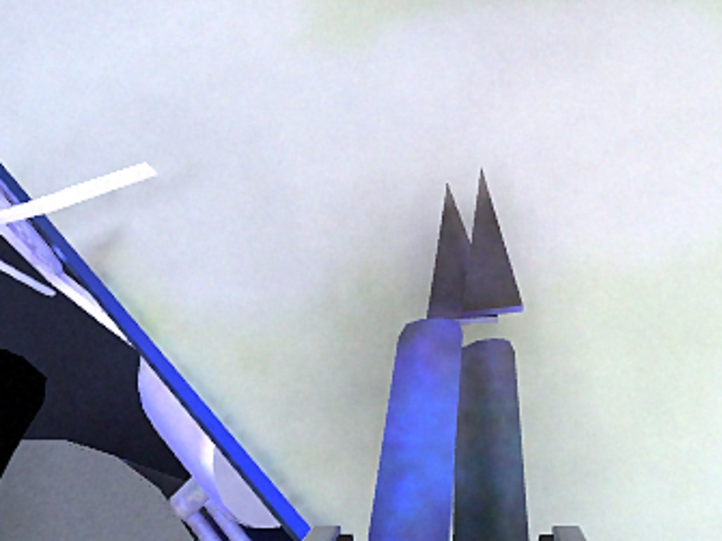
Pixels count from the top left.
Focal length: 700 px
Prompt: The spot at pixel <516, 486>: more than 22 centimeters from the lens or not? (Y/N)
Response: N

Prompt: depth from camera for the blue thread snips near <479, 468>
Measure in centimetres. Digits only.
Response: 11.0

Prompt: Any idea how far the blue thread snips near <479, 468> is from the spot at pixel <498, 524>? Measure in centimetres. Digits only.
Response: 0.9

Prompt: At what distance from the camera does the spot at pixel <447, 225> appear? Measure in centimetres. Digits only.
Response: 15.4

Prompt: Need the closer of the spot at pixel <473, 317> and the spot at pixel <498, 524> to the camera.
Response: spot at pixel <498, 524>

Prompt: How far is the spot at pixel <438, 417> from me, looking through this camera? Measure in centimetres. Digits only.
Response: 11.8

